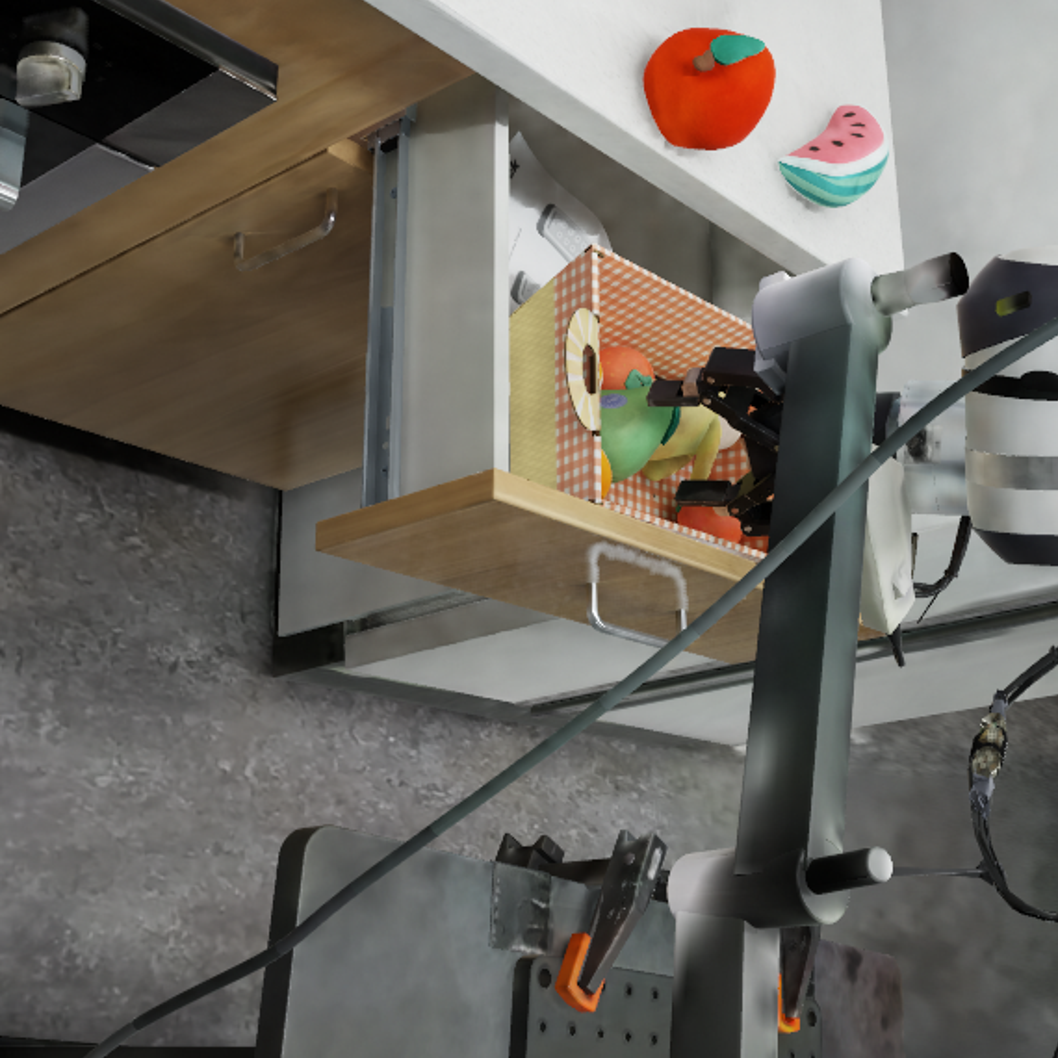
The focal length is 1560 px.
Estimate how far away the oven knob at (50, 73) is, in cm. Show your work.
Actual span: about 3.7 cm
Opposite edges: (50, 38), (50, 105)
Span in pixels = 105 - 38 = 67 px
Depth = focal length * actual span / span in pixels = 1560 * 3.7 / 67 = 86.1 cm
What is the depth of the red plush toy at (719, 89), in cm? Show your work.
Actual span: about 8.4 cm
Opposite edges: (644, 89), (774, 89)
Span in pixels = 774 - 644 = 130 px
Depth = focal length * actual span / span in pixels = 1560 * 8.4 / 130 = 100.8 cm
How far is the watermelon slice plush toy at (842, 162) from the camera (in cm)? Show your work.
Actual span: about 5.7 cm
Opposite edges: (818, 135), (866, 190)
Span in pixels = sqrt((866 - 818)^2 + (190 - 135)^2) = 73 px
Depth = focal length * actual span / span in pixels = 1560 * 5.7 / 73 = 121.8 cm
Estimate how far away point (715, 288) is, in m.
1.348
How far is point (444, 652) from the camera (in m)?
1.650
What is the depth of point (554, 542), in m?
0.955
